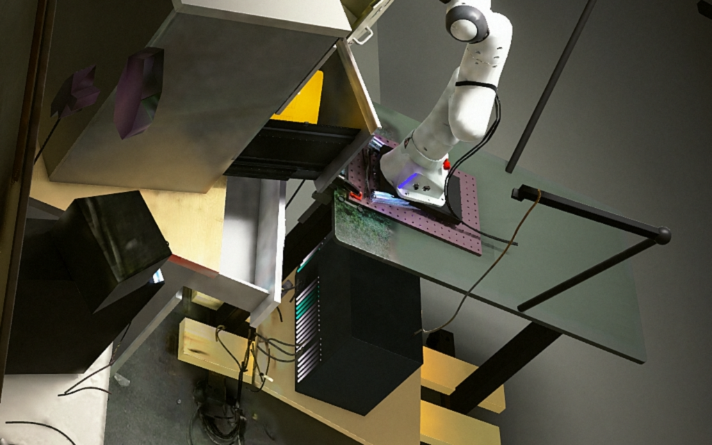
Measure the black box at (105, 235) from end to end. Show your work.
True size ≈ 23.0 cm
Endpoints: (85, 197), (134, 289)
Apparent size = sqrt((134 - 85)^2 + (289 - 197)^2) = 104 px
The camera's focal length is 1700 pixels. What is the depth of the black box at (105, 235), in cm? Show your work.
Depth = focal length * true size / apparent size = 1700 * 23.0 / 104 = 376.0 cm
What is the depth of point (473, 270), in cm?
484.9
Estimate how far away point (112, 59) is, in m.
3.917
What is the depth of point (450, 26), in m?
4.327
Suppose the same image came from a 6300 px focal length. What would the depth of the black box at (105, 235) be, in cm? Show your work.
Depth = focal length * true size / apparent size = 6300 * 23.0 / 104 = 1393.3 cm
